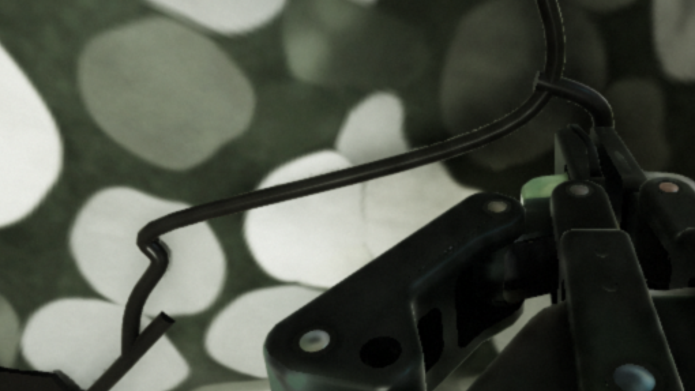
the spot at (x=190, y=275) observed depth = 207 mm
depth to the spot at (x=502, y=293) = 117 mm
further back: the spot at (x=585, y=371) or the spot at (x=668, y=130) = the spot at (x=668, y=130)
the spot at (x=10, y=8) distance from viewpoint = 172 mm
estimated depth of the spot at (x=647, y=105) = 159 mm
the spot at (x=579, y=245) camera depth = 90 mm
